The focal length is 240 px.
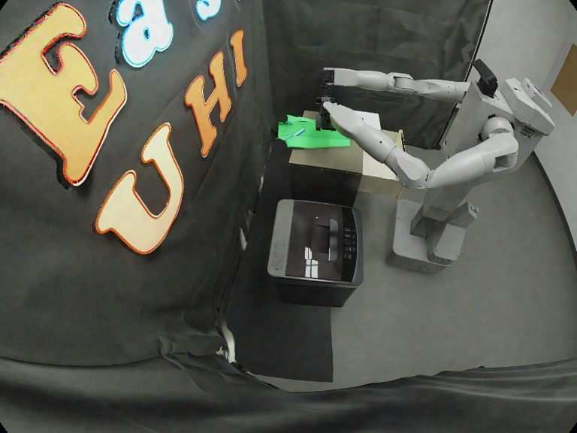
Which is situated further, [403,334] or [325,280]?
[403,334]

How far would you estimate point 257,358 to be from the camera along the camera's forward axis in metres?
1.503

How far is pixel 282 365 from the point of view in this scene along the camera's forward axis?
1472 millimetres

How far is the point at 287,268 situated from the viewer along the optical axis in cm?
112.1

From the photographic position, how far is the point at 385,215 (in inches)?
79.78

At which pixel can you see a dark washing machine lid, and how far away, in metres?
(318,255), 1.157 metres

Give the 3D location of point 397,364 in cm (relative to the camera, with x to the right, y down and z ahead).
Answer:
(78.1, 105.4, 140.2)

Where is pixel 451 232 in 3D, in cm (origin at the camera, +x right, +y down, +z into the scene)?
(112.7, 11.1, 142.3)

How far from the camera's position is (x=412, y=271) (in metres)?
1.749

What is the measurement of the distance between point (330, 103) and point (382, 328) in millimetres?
1513

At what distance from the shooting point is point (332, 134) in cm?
120.3

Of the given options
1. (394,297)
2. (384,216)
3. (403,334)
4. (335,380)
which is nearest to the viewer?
(335,380)

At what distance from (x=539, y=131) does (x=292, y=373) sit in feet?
6.386

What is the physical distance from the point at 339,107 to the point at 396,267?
4.552 feet

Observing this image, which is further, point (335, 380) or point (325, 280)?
point (335, 380)

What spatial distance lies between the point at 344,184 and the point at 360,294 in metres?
0.930

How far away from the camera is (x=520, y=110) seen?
588 mm

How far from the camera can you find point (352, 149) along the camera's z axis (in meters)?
1.174
